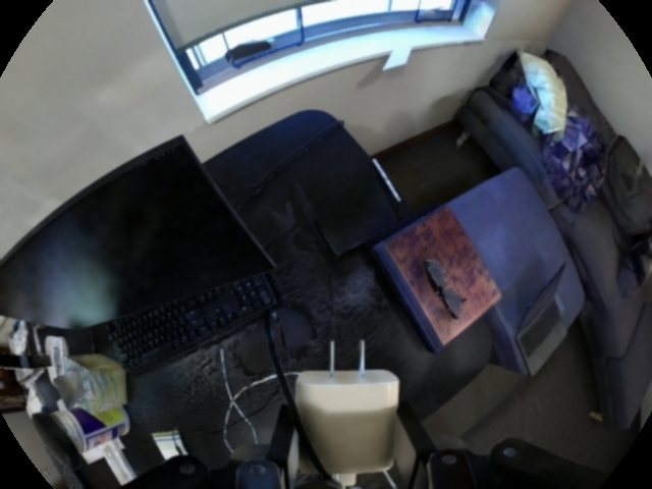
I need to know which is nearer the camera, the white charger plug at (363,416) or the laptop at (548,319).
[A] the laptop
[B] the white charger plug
B
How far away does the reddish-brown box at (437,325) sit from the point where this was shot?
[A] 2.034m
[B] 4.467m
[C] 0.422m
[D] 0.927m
C
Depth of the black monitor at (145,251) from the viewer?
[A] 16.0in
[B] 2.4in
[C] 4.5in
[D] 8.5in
D
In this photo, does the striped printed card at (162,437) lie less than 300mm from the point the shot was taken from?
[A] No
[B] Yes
A
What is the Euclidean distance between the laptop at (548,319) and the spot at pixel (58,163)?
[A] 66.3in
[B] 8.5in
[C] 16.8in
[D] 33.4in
A
